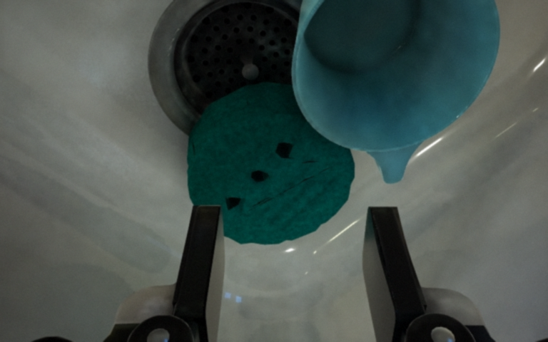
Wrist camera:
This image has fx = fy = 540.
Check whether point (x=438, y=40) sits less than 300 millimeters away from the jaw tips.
Yep
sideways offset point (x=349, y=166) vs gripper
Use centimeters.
3.9 centimeters to the right.
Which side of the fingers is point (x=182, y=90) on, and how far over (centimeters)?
Close to 5.9 centimeters to the left.
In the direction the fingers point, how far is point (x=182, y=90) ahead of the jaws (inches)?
It's 6.9 inches.
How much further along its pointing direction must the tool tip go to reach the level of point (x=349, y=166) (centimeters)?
14.6 centimeters or so.
